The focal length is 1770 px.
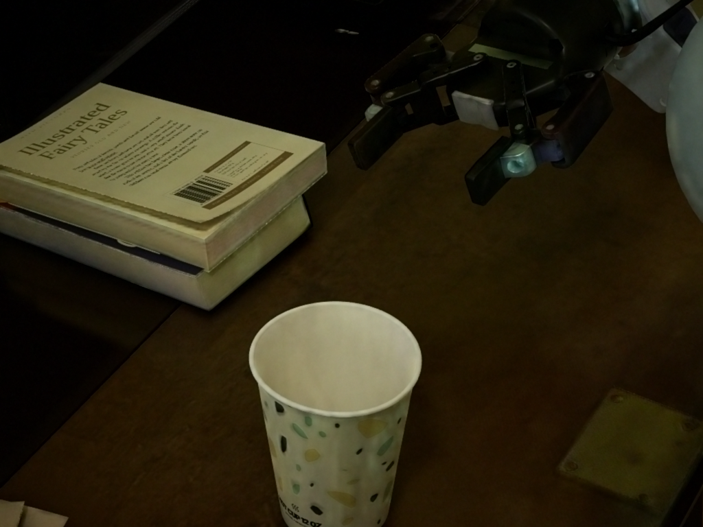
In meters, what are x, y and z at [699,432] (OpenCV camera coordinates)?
(0.203, 0.098, 1.031)

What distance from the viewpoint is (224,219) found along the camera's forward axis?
1089 millimetres

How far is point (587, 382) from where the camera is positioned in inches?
41.86

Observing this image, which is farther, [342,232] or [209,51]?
[209,51]

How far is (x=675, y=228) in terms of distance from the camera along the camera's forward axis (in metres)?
1.181

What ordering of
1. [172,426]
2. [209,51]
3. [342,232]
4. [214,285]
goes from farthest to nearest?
[209,51] > [342,232] > [214,285] > [172,426]

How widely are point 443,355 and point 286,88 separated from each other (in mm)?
323

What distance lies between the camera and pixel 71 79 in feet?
4.453

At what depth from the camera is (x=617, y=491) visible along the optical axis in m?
0.994

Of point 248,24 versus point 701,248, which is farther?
point 248,24

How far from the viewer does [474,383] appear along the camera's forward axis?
1.061 meters

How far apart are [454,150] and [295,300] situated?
0.645 feet

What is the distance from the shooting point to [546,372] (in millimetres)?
1069

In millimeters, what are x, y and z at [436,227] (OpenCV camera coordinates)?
(56, -24, 1178)

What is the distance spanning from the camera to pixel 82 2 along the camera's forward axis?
1368 millimetres

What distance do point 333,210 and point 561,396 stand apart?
0.739ft

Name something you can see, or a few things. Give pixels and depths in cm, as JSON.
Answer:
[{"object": "white paperback book", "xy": [160, 203], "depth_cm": 109.6}, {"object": "patterned cup", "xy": [317, 423], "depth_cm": 88.9}, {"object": "thick book", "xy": [62, 237], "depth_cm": 115.0}]

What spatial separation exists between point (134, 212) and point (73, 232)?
0.054 meters
